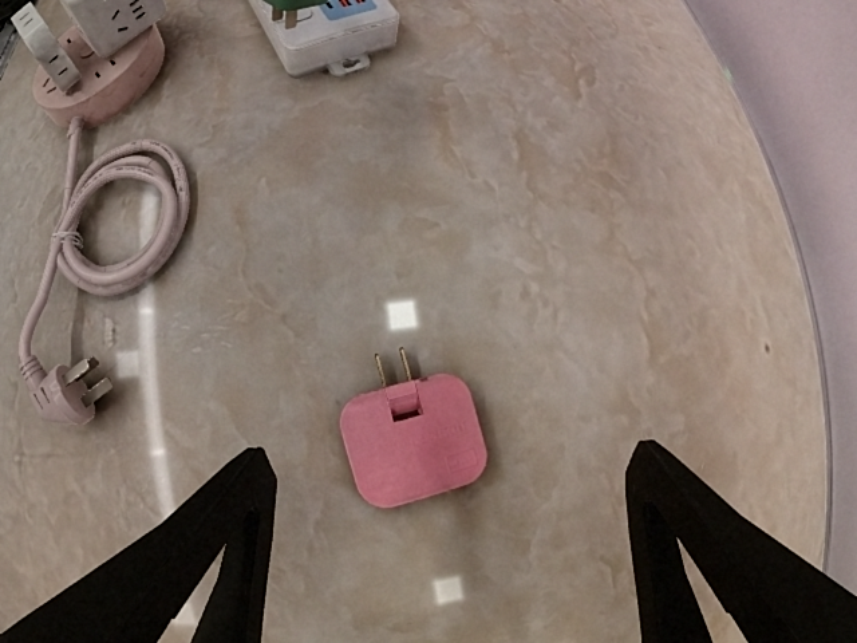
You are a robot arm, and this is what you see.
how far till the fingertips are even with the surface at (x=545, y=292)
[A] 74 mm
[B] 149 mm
B
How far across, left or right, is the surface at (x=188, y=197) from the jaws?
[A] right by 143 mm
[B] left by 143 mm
B
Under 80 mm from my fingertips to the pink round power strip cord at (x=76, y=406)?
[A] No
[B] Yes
A
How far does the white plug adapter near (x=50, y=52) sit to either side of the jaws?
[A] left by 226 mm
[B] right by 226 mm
A
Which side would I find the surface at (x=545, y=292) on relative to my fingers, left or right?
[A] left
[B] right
B
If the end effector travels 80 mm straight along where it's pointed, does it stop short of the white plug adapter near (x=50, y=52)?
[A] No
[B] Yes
B
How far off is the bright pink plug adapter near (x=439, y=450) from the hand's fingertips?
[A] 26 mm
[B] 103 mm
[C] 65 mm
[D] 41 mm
B
